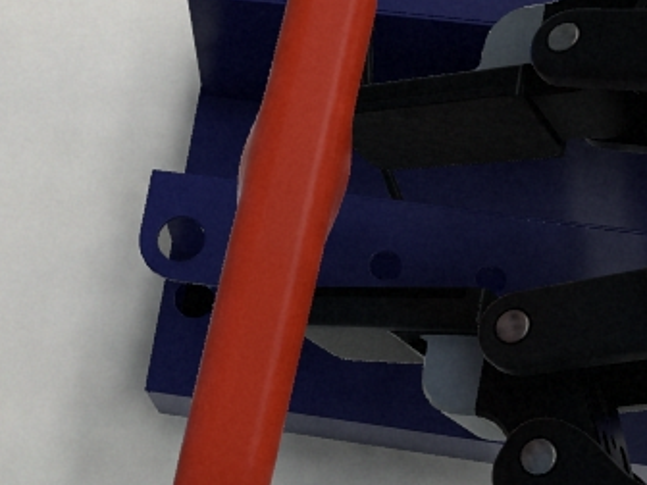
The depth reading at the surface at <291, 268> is 14.5 cm.
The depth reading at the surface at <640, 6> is 17.3 cm.
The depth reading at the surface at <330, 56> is 15.4 cm.
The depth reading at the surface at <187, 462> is 14.1 cm.
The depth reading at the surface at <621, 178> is 28.4 cm.
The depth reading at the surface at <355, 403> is 26.2 cm.
